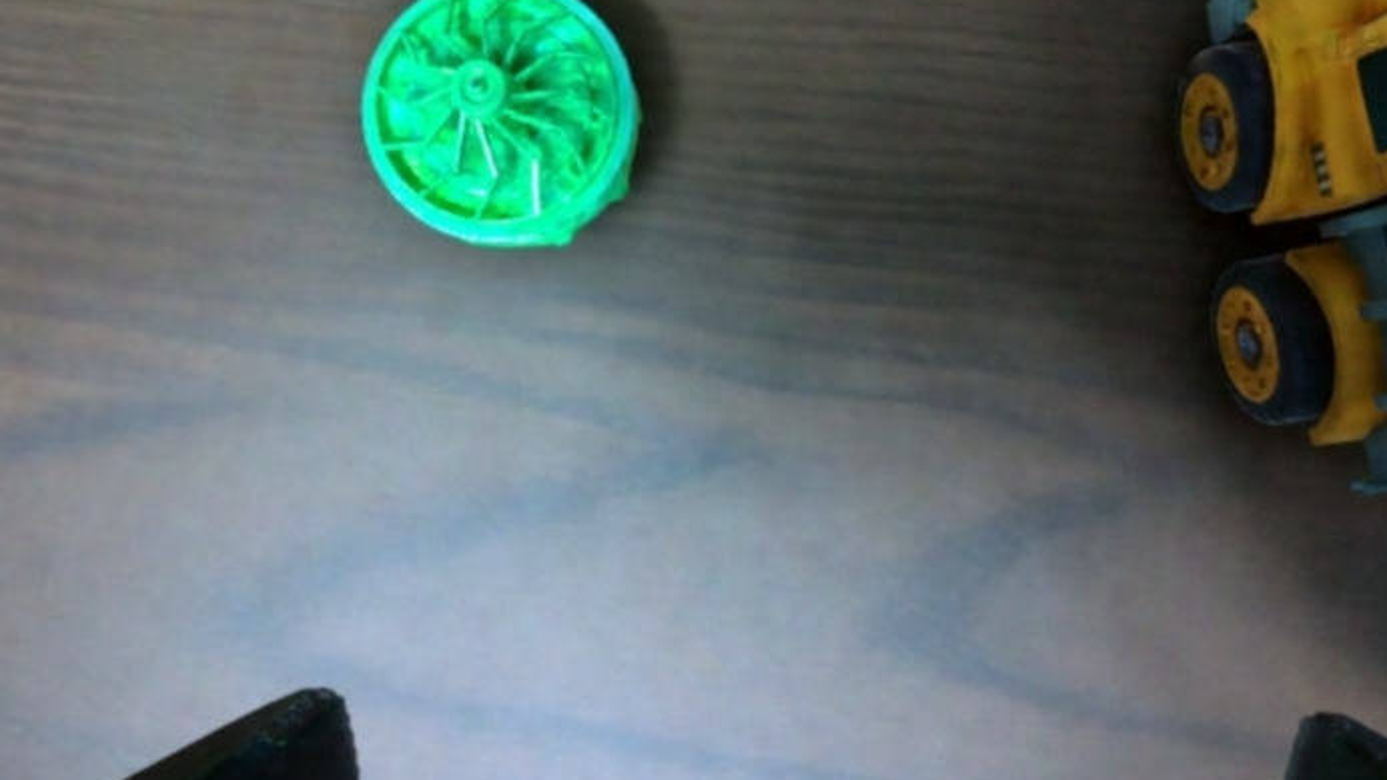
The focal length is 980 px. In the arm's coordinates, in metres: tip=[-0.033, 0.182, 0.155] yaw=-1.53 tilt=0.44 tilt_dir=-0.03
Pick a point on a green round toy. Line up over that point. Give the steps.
Green round toy: at (484, 73)
Spot straight below the gripper: (787, 549)
Offset right in the picture: about -0.055 m
Offset up in the picture: about 0.087 m
Picture right, in the arm's axes = (cos(yaw), sin(yaw)) = (cos(-1.53), sin(-1.53)) = (0.041, -0.999)
Picture up, in the arm's axes = (-sin(yaw), cos(yaw)) = (0.999, 0.041)
Move = offset right * picture right + offset up * picture up = -0.055 * (0.041, -0.999) + 0.087 * (0.999, 0.041) = (0.085, 0.059) m
New position = tip + move = (-0.033, 0.182) + (0.085, 0.059) = (0.052, 0.241) m
Length of the move = sqrt(0.085^2 + 0.059^2) = 0.103 m
Lined up before the move (within 0.02 m)? 0.103 >= 0.02, so no
